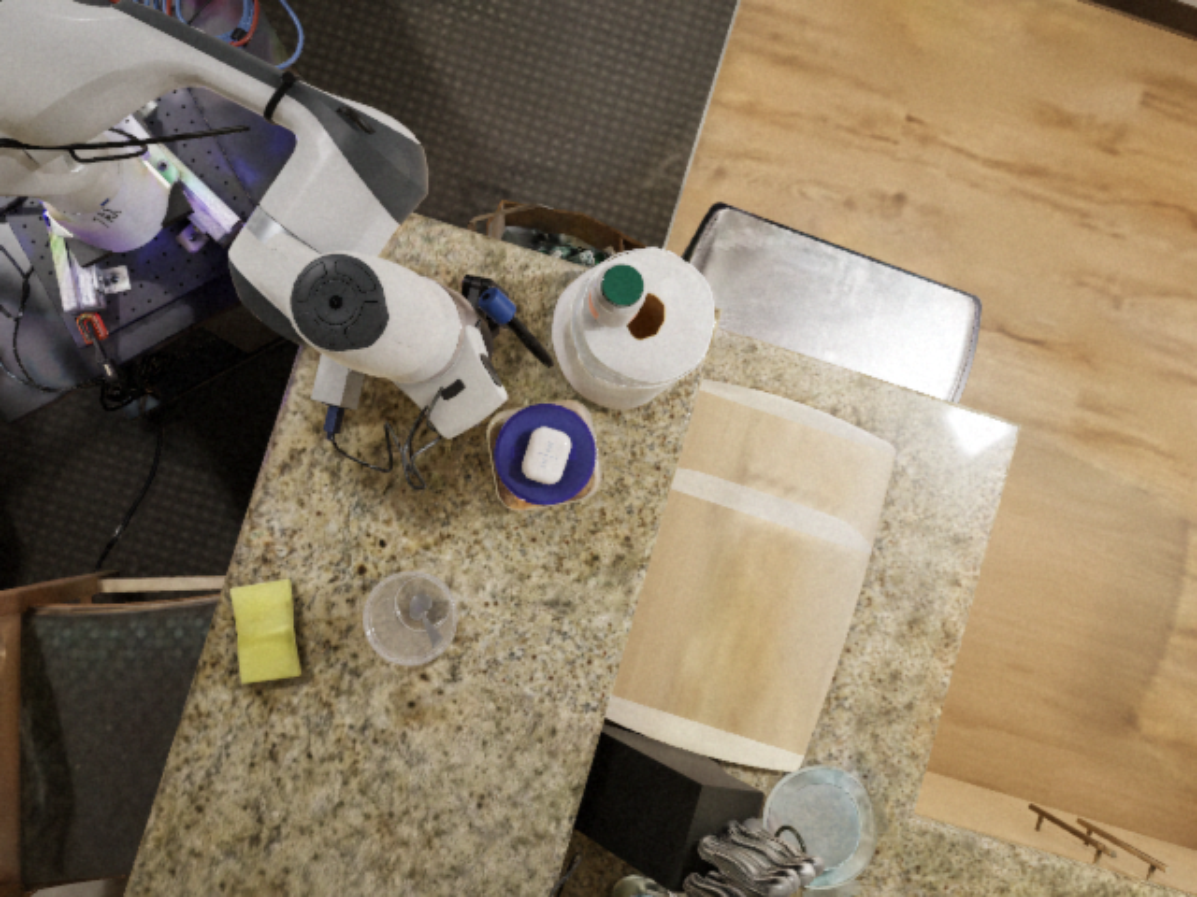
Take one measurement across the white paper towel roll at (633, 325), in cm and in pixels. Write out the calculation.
Physical span ≈ 14.4 cm
Edges: (594, 267), (673, 384)
Apparent span = √((673 − 594)² + (384 − 267)²) = 141 px
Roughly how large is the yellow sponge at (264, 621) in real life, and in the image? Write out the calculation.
Physical span ≈ 11.7 cm
Edges: (260, 583), (271, 679)
Apparent span = √((271 − 260)² + (679 − 583)²) = 97 px
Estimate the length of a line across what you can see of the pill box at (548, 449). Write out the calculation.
Physical span ≈ 6.0 cm
Edges: (538, 481), (555, 429)
Apparent span = √((555 − 538)² + (481 − 429)²) = 55 px
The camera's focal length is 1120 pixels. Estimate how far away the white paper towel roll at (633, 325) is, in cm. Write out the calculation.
Depth = focal length × physical span ÷ apparent span = 1120 × 14.4 ÷ 141 = 114.4 cm
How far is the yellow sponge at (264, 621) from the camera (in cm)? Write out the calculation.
Depth = focal length × physical span ÷ apparent span = 1120 × 11.7 ÷ 97 = 135.1 cm
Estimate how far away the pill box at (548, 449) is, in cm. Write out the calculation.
Depth = focal length × physical span ÷ apparent span = 1120 × 6.0 ÷ 55 = 122.2 cm
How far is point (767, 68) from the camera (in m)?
2.44
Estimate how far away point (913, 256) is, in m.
2.45
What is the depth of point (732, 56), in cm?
243.9
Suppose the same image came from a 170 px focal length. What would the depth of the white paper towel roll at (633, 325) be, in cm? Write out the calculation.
Depth = focal length × physical span ÷ apparent span = 170 × 14.4 ÷ 141 = 17.4 cm
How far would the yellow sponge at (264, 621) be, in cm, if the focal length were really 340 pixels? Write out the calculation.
Depth = focal length × physical span ÷ apparent span = 340 × 11.7 ÷ 97 = 41.0 cm
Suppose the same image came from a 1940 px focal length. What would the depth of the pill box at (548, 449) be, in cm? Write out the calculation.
Depth = focal length × physical span ÷ apparent span = 1940 × 6.0 ÷ 55 = 211.6 cm
